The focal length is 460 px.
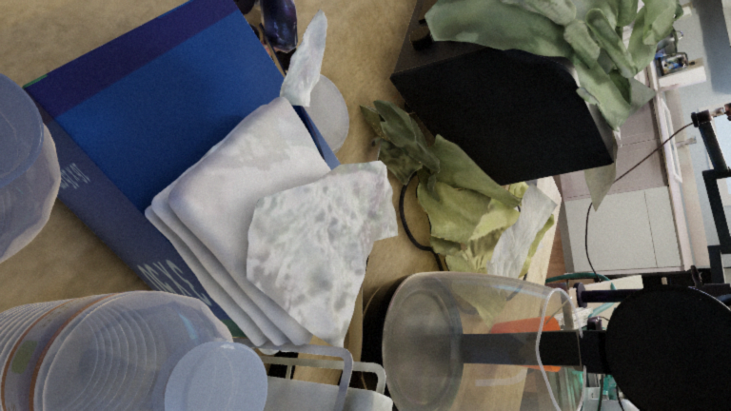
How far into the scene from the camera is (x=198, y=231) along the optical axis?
0.225 meters

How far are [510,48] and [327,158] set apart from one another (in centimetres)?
24.6

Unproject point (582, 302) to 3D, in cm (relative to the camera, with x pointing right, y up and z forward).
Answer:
(59.8, -26.5, 125.9)

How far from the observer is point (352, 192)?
0.968 feet

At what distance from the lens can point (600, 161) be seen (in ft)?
1.864

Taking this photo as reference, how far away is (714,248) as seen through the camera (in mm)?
1166

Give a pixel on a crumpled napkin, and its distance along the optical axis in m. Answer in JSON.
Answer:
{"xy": [523, 233], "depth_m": 0.613}

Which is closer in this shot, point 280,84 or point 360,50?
point 280,84

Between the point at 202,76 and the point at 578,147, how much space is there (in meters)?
0.453

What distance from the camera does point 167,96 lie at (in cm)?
26.9

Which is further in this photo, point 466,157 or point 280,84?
point 466,157

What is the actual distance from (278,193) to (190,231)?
49mm

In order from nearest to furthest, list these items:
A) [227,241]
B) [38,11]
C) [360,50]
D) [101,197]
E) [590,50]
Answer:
[227,241]
[101,197]
[38,11]
[590,50]
[360,50]

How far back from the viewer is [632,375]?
40.1 centimetres

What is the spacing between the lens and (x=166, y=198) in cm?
22.8

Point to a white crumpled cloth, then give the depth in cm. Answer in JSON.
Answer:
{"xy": [299, 279], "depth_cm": 25.3}

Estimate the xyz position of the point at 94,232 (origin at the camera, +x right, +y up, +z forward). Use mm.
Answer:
(-172, -17, 291)

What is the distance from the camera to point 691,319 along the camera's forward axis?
0.375m

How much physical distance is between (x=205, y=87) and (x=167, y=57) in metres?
0.027
